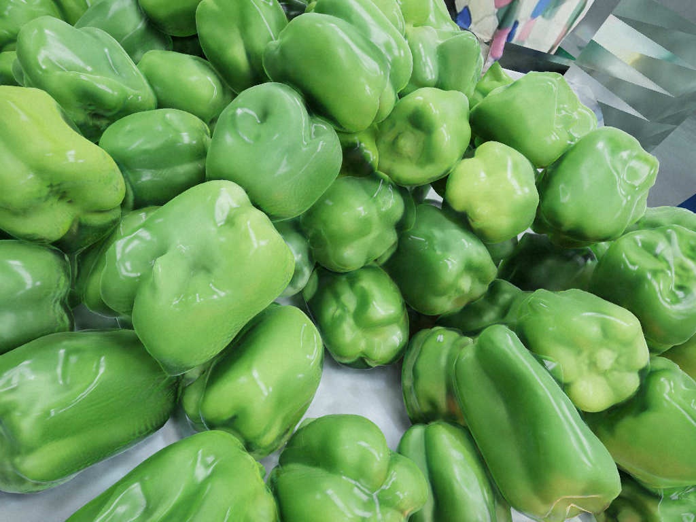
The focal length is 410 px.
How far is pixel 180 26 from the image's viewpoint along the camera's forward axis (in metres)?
0.38

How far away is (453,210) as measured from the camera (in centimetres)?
33.2

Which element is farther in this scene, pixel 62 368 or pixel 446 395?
pixel 446 395

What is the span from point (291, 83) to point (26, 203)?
0.17m

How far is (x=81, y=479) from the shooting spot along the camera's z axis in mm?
239

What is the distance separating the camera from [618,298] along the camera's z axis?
0.29 metres

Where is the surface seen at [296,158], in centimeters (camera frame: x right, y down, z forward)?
(-3.3, -6.5, 25.9)

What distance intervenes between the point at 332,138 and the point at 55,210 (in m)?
0.17

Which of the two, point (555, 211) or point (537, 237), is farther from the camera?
point (537, 237)

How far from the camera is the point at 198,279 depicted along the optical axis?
22.4 cm

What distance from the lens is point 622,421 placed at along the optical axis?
275 mm

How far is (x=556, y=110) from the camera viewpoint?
0.34 metres

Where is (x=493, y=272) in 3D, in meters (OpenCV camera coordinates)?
(0.121, 0.010, 0.340)

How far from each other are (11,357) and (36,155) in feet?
0.35

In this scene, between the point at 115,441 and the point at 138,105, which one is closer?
the point at 115,441

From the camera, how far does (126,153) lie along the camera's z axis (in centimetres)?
27.5

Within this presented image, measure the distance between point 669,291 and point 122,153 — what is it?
0.39 m
